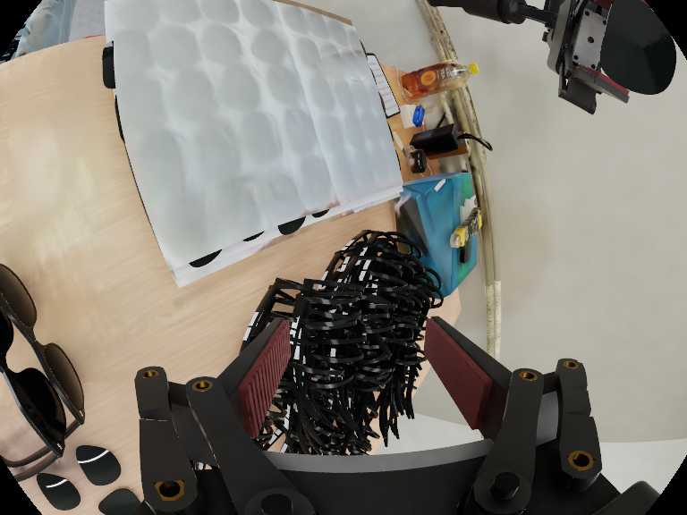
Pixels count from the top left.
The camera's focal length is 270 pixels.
distance from the black sunglasses at (56, 364) to the bubbled sheet at (241, 132):
25.9 centimetres.
distance from the surface at (451, 190) to the surface at (269, 88):
36.9 centimetres.
distance from the surface at (134, 66) to the surface at (314, 315):
31.2 centimetres.
distance from the surface at (262, 4) to the surface at (252, 363):
38.0 centimetres.
farther from lens, the black sunglasses at (56, 364) or the surface at (269, 88):
The surface at (269, 88).
depth separation the bubbled sheet at (241, 132) to the surface at (451, 190):
25.3 centimetres.
viewer distance to the surface at (421, 226):
50.2 centimetres.
